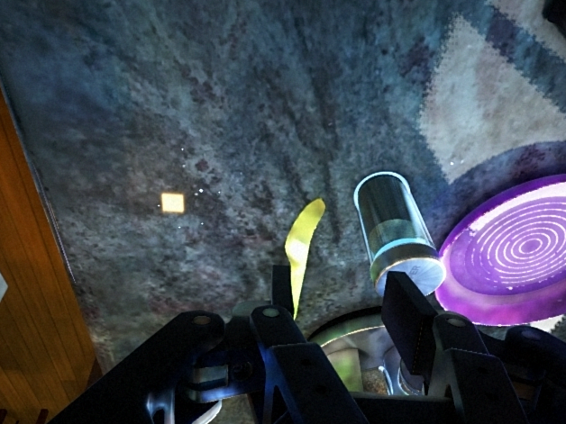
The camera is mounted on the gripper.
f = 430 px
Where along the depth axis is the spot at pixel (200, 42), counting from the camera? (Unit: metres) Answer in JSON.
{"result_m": 0.259}
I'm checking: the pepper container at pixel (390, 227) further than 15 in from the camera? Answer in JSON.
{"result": false}
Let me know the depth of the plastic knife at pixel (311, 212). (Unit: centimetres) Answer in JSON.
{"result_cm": 34.8}
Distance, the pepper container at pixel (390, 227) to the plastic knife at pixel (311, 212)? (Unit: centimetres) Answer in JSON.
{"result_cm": 8.5}
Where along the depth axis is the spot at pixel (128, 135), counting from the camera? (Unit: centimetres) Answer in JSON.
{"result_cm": 29.9}
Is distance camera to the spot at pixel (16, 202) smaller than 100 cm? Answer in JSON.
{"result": false}
